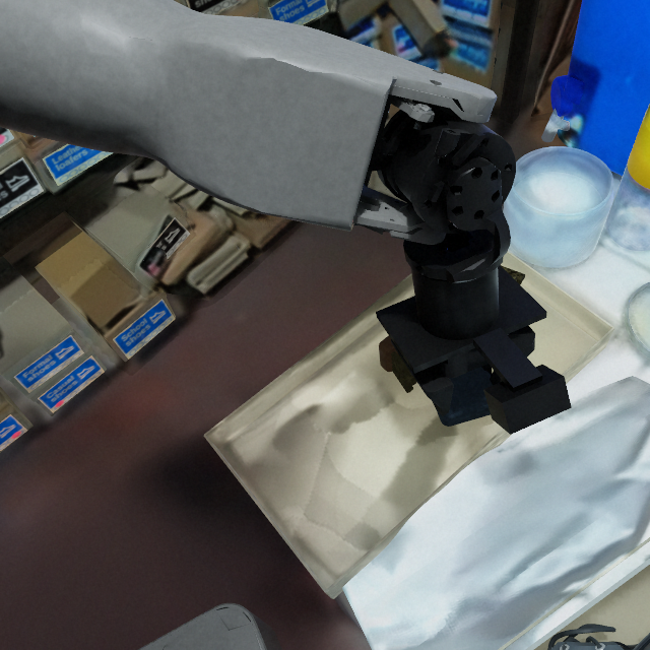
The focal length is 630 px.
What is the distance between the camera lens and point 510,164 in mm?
355

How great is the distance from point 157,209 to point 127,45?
38.69 inches

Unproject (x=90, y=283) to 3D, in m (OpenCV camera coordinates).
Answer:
(-0.527, -0.093, 1.424)

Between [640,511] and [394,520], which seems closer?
[640,511]

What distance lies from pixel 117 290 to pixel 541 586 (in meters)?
1.199

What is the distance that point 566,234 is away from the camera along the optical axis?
0.569m

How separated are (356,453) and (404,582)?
5.02 inches

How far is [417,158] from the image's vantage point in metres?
0.350

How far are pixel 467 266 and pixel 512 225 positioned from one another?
244mm

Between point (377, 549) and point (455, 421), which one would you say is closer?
point (377, 549)

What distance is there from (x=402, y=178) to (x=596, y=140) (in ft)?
1.254

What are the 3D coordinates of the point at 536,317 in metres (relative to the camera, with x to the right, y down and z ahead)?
(0.146, -0.005, 0.437)

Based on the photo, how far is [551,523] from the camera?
1.401ft

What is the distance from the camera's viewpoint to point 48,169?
1.064m

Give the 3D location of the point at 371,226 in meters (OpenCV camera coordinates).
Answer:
(0.028, -0.060, 0.387)

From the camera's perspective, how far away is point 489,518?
1.467 feet

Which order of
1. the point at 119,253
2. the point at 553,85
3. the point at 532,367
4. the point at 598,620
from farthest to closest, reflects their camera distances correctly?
the point at 119,253 > the point at 553,85 > the point at 598,620 > the point at 532,367

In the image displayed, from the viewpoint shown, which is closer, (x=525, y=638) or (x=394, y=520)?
(x=525, y=638)

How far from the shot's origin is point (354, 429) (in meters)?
0.547

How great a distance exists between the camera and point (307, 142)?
0.340 meters

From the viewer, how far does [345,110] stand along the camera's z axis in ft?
1.085

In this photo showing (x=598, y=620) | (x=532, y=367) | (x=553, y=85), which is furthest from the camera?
(x=553, y=85)

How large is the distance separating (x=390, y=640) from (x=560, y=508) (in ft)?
0.478
